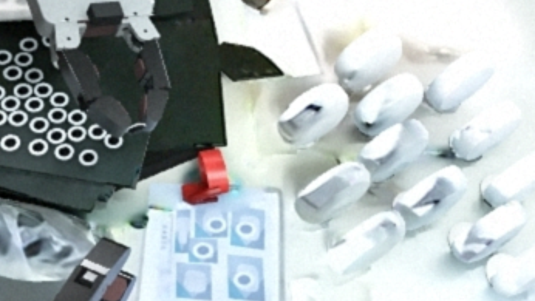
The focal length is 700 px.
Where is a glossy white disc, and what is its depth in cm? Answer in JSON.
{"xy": [297, 133], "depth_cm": 114.4}
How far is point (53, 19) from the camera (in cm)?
91.3
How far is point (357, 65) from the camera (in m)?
1.207
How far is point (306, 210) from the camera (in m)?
1.069
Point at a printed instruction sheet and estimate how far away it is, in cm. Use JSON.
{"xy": [224, 264], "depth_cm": 108.6}
